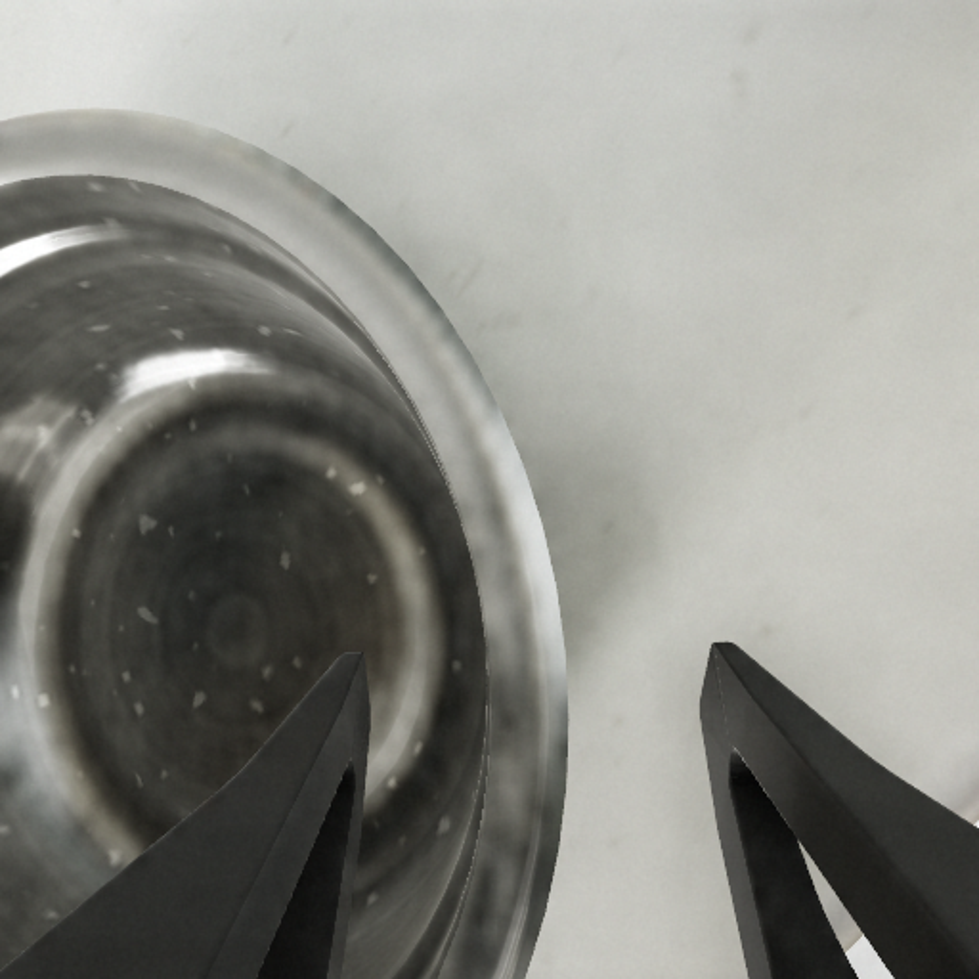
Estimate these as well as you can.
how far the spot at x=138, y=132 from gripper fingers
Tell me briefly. roughly 3.9 inches
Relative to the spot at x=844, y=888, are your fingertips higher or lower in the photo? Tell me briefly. In the photo, the fingertips appear higher than the spot at x=844, y=888.
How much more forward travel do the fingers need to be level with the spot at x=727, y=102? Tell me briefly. 3.2 inches more.
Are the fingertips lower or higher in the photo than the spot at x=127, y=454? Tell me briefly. The fingertips are lower in the photo.
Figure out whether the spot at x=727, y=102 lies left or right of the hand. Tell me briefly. Right!
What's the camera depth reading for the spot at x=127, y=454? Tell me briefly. Approximately 7.6 inches.
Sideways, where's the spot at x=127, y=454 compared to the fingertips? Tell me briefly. Probably 3.6 inches to the left.
